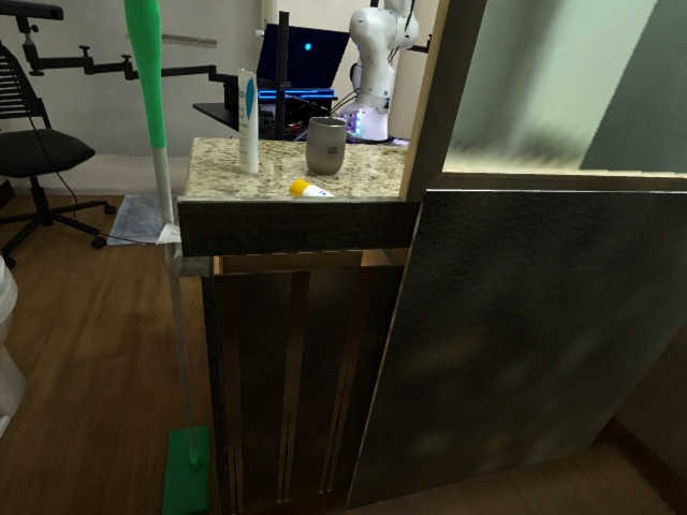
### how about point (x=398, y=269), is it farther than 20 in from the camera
yes

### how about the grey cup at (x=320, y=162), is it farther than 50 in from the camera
no

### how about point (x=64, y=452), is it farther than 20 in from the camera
yes

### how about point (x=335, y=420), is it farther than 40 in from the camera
no

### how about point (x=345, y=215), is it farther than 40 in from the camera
no

